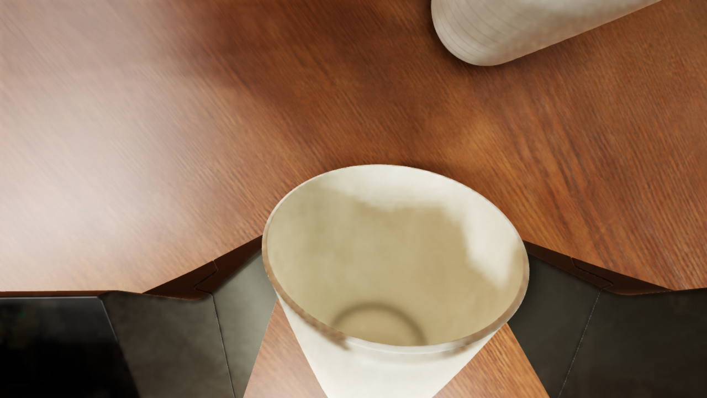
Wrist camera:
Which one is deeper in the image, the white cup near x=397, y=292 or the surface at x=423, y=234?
white cup near x=397, y=292
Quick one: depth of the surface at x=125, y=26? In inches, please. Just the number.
5.3
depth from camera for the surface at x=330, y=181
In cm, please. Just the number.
11.1
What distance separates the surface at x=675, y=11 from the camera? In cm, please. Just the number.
14.3
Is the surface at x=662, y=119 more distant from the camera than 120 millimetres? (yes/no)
yes
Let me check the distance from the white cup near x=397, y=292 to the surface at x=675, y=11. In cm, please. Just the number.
20.3
